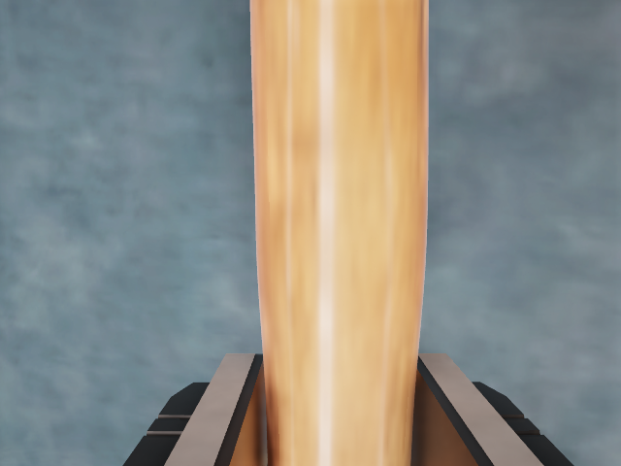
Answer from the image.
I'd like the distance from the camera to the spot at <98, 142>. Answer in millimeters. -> 112 millimeters
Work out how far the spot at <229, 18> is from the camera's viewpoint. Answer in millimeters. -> 105 millimeters
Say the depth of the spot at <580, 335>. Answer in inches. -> 4.8 inches
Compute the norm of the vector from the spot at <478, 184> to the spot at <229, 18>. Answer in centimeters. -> 7.6 centimeters
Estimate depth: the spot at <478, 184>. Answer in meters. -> 0.113 meters
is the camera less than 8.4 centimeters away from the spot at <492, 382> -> no
